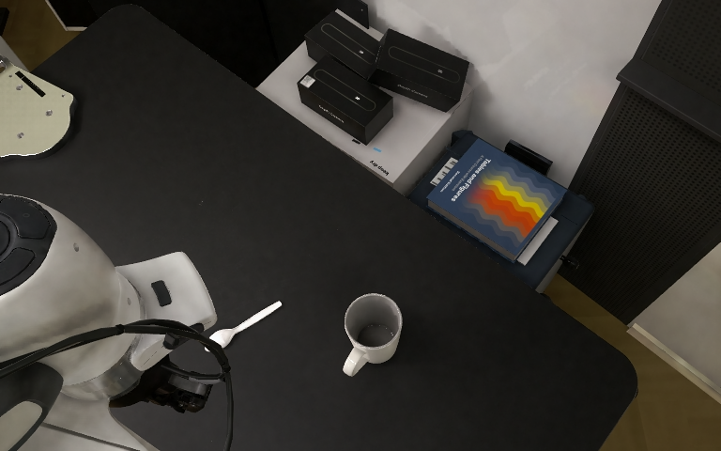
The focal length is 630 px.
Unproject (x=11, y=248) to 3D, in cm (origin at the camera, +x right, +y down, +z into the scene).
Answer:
(-18.1, 1.2, 33.0)

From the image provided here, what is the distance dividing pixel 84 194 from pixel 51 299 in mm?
932

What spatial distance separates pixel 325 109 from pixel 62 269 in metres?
1.146

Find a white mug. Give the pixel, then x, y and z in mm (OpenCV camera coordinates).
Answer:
(372, 343), at (19, 193, 1038)

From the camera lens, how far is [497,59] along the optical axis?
1365 millimetres

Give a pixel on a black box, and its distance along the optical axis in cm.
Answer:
(395,54), 138.1 cm

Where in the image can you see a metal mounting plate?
(37, 127)

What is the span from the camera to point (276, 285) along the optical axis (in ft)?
3.602

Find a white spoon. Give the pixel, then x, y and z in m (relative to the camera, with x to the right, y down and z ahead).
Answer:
(222,338), at (-0.227, 0.187, 1.049)

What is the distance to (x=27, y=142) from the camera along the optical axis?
4.047 ft

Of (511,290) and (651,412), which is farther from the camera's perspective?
(651,412)

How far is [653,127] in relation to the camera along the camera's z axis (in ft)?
3.852

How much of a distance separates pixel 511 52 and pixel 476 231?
38.3cm

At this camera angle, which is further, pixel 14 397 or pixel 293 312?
pixel 293 312

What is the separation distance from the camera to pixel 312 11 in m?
1.744

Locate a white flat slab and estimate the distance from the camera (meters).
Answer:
[528,255], 1.379 meters

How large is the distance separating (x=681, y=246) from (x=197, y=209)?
101.1 cm

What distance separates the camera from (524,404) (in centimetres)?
98.9

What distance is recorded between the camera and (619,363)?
3.308 ft

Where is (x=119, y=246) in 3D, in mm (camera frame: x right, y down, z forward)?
(-435, 38, 1147)

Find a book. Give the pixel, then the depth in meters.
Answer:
(514, 191), 1.408 meters

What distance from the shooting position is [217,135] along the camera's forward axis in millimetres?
1238

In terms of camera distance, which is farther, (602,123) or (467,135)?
(467,135)
